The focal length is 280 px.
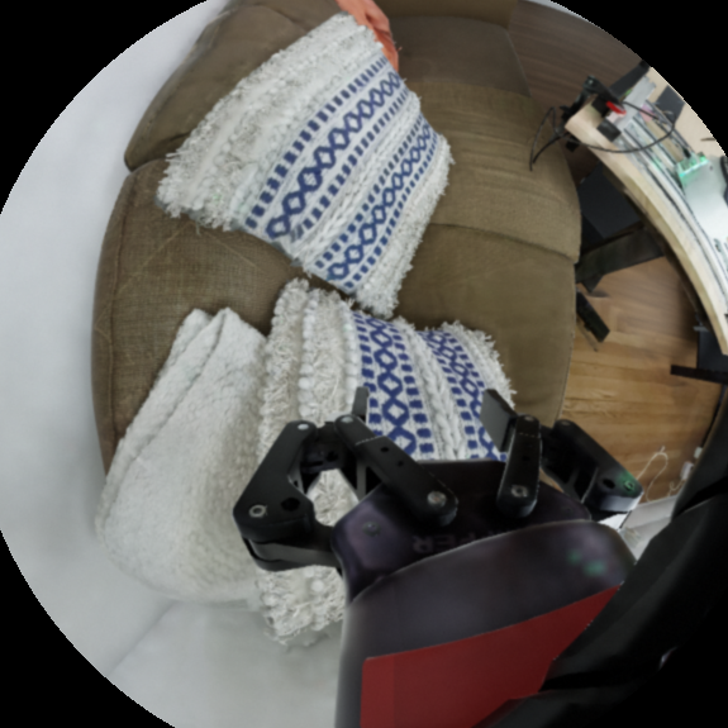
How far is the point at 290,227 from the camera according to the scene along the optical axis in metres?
0.37

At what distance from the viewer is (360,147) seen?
1.149 feet

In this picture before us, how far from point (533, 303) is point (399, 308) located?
1.003 ft

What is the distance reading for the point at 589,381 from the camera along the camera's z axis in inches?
36.66

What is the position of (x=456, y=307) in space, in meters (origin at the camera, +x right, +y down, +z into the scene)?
(0.196, -0.123, 0.572)

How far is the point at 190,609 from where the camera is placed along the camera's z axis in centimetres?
49.9

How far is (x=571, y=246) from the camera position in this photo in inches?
20.48

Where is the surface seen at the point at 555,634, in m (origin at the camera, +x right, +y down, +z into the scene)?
(0.022, 0.032, 0.016)

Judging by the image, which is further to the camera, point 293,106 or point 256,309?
point 256,309

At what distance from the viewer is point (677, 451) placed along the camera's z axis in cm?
81.6

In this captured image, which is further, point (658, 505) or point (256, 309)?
point (658, 505)

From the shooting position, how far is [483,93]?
49.1 centimetres

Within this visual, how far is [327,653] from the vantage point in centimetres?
45.0

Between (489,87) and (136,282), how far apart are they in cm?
98.7

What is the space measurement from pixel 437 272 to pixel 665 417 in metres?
1.50

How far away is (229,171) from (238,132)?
0.05 metres

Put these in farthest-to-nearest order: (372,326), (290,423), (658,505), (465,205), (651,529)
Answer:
(658,505) > (651,529) > (465,205) > (372,326) > (290,423)

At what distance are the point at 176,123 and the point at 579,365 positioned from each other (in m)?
1.41

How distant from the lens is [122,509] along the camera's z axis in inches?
9.43

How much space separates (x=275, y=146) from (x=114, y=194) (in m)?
0.45

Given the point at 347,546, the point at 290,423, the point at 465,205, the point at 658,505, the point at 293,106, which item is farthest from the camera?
the point at 658,505

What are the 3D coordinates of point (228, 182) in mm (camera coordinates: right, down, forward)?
(-166, -219, 267)
